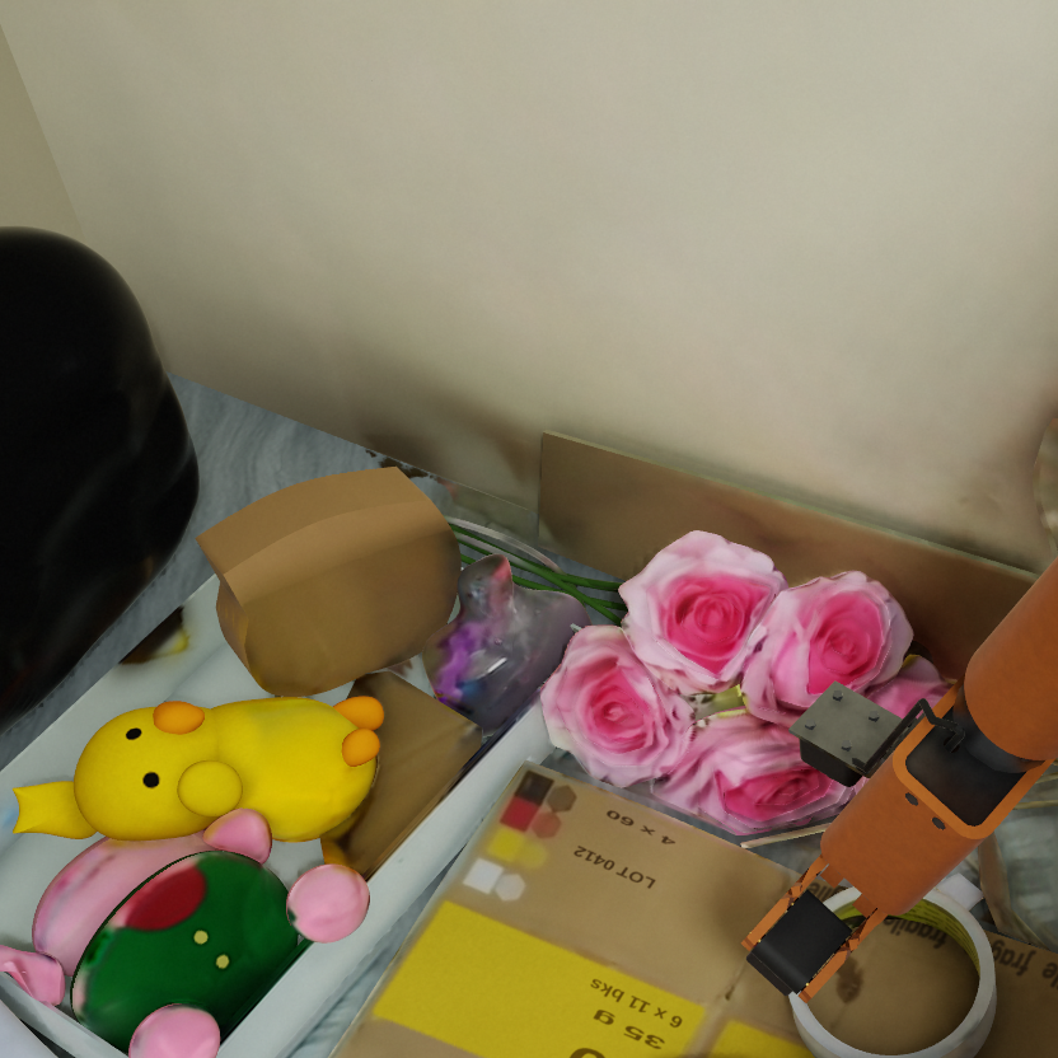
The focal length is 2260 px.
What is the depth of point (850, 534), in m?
1.117
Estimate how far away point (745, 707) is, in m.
1.102
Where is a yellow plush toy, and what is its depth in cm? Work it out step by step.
Location: (294, 750)
Edges: (75, 773), (376, 768)
Size in the image = √((376 - 75)² + (773 - 768)²) = 301 px
Physical size ≈ 14.0 cm
Depth = focal length · physical size / size in the image = 2260 · 14.0 / 301 = 105.1 cm
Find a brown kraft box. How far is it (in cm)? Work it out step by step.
Location: (322, 588)
Edges: (220, 623), (452, 531)
Size in the image = √((452 - 220)² + (623 - 531)²) = 250 px
Physical size ≈ 12.3 cm
Depth = focal length · physical size / size in the image = 2260 · 12.3 / 250 = 111.2 cm
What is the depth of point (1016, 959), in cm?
103.7
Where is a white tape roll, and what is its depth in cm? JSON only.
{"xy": [832, 1051], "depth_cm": 99.0}
